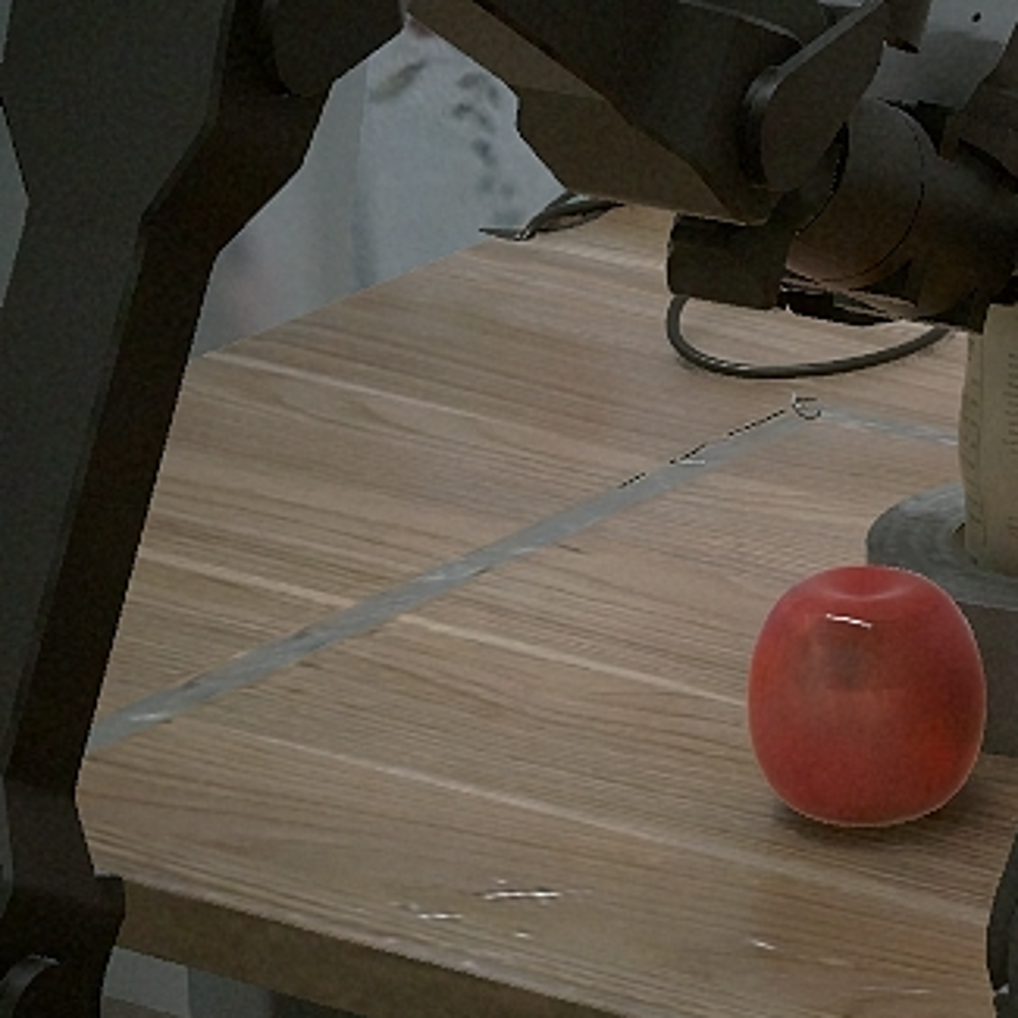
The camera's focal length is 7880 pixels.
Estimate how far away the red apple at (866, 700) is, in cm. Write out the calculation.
Real span ≈ 7.9 cm
Endpoints: (866, 567), (866, 826)
Span in the image = 826 − 567 = 259 px
Depth = focal length × real span ÷ span in the image = 7880 × 7.9 ÷ 259 = 240.4 cm
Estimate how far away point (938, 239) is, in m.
2.34
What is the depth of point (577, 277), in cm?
290.3
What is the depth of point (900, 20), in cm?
230.1
